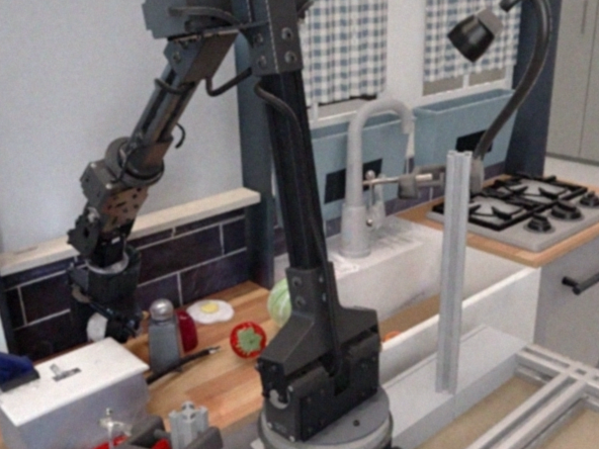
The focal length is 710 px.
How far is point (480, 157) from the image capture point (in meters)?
0.64

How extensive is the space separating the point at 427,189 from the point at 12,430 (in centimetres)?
82.1

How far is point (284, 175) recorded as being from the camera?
469 millimetres

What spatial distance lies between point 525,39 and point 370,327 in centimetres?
94.3

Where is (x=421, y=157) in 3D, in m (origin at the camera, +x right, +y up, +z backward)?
(0.204, 0.113, -1.184)

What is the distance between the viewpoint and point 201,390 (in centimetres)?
73.1

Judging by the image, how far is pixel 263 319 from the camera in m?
0.87

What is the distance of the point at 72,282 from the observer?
0.74 m

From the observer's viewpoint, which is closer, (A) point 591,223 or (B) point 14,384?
(B) point 14,384

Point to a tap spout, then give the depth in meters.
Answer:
(406,119), 1.033 meters

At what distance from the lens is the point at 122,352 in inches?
26.93

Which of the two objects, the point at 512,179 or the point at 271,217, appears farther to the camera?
the point at 512,179

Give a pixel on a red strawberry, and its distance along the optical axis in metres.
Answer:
(245, 334), 0.767 metres

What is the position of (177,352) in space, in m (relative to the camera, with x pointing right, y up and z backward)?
(-0.129, -0.136, -0.758)

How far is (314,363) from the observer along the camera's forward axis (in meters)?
0.48

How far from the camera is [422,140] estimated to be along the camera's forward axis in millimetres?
1170

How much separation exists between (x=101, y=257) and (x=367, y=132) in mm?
481

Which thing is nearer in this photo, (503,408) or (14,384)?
(14,384)

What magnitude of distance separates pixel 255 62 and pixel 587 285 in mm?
787
